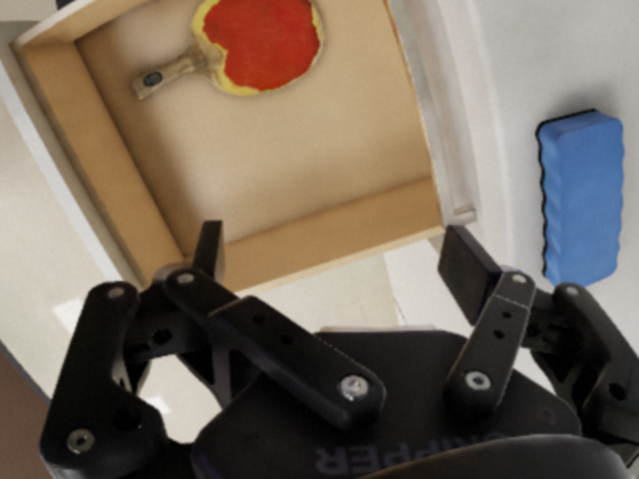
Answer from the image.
> Let me know the depth of the red ping pong paddle near (x=246, y=45).
A. 1088mm
B. 503mm
B
> Could you check if the spot at pixel (x=55, y=149) is closer to the camera than 600mm?
A. No
B. Yes
B
> What distance separates the red ping pong paddle near (x=246, y=45) from the spot at pixel (x=29, y=275)?
A. 1848mm
B. 627mm
C. 3172mm
D. 1076mm
D
> farther from camera: the spot at pixel (x=155, y=459) or the blue sponge near (x=582, y=150)?
A. the blue sponge near (x=582, y=150)
B. the spot at pixel (x=155, y=459)
A
> Which lies at the greater depth: the spot at pixel (x=294, y=201) or the spot at pixel (x=2, y=315)?
A. the spot at pixel (x=294, y=201)
B. the spot at pixel (x=2, y=315)
B
